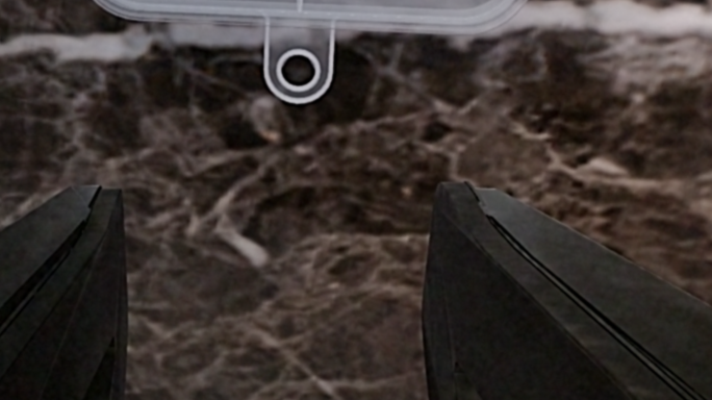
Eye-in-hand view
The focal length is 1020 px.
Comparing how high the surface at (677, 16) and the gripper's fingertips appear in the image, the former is higher.
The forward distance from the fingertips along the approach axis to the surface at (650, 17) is 7.7 centimetres.
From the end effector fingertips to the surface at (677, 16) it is 10.2 centimetres.
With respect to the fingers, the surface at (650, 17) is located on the right.
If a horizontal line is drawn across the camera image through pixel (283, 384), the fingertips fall above it.
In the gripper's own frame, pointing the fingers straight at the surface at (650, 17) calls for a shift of 6.2 centimetres right and 1.1 centimetres down.
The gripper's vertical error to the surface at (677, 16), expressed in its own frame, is 1.1 centimetres down.
